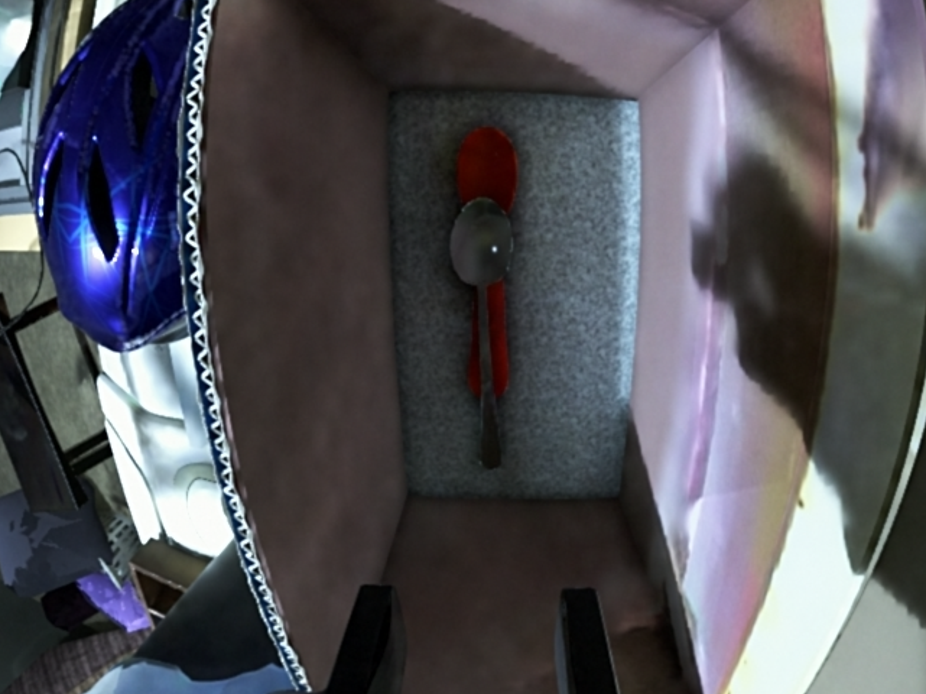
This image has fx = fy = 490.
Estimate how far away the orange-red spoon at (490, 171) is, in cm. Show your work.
Physical span: about 3.4 cm
Edge pixels: (456, 171), (517, 171)
Span in pixels = 517 - 456 = 61 px
Distance from the camera = focal length * physical span / span in pixels = 490 * 3.4 / 61 = 27.3 cm
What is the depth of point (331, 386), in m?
0.183
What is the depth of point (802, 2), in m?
0.098
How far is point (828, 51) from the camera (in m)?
0.092
